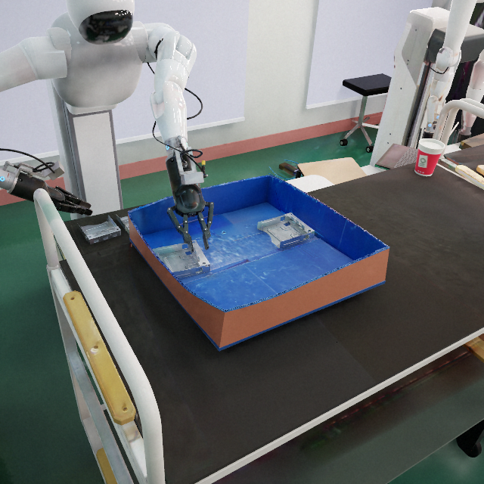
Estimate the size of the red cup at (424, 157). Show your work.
Real span ≈ 12.9 cm
Endpoints: (417, 173), (434, 139)
Span in pixels = √((434 − 417)² + (173 − 139)²) = 38 px
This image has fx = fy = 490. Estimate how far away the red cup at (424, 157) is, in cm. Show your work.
Depth = focal length × real span / span in pixels = 490 × 12.9 / 38 = 166.3 cm
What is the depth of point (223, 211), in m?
1.43
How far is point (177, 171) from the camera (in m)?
1.22
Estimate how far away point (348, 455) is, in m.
1.50
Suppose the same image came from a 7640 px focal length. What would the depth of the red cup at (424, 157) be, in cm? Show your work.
Depth = focal length × real span / span in pixels = 7640 × 12.9 / 38 = 2593.6 cm
